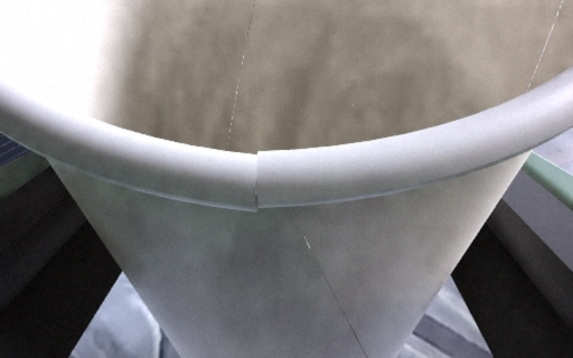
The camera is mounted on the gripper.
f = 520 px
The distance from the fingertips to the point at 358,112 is 2.0 cm.
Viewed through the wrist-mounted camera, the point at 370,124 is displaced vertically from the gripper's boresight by 1.1 cm up.
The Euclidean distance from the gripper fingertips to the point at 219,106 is 2.1 cm.
